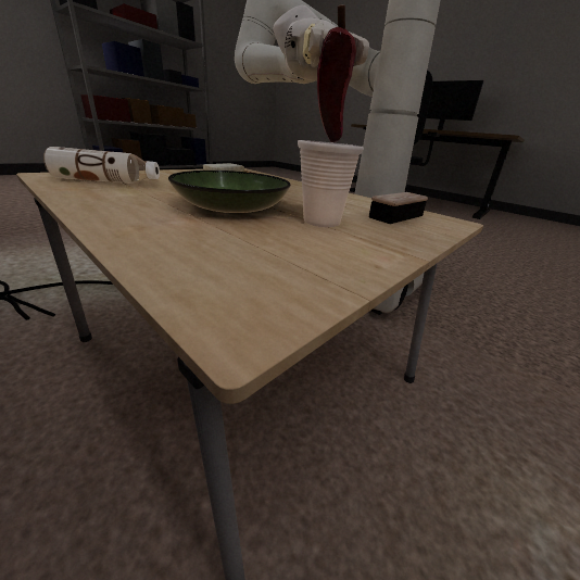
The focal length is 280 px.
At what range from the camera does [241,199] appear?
1.395ft

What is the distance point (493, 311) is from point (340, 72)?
1150 millimetres

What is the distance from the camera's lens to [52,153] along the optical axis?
0.590m

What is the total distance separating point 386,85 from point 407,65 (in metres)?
0.069

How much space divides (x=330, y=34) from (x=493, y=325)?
110.2 cm

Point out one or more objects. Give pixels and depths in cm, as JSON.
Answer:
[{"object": "dark red pepper", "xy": [332, 50], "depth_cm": 33.6}, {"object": "white plastic bottle", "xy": [91, 160], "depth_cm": 59.7}, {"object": "green bowl", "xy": [198, 190], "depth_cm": 41.6}, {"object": "white plastic cup", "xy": [330, 183], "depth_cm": 40.9}]

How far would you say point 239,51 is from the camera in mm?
766

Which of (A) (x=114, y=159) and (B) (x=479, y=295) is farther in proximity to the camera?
(B) (x=479, y=295)

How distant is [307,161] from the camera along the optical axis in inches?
15.99

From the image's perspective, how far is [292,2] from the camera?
737 mm

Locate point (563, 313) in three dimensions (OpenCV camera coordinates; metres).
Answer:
(1.167, 0.097, 1.126)

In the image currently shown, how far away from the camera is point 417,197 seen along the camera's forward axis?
528mm

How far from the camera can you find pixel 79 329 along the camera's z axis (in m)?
0.831

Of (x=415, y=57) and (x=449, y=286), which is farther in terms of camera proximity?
(x=449, y=286)

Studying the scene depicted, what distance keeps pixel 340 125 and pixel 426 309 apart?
470 millimetres

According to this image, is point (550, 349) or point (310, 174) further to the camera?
point (550, 349)

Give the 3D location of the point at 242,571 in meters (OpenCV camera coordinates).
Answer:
(-0.058, 0.360, 0.393)

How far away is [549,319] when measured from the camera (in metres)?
1.077
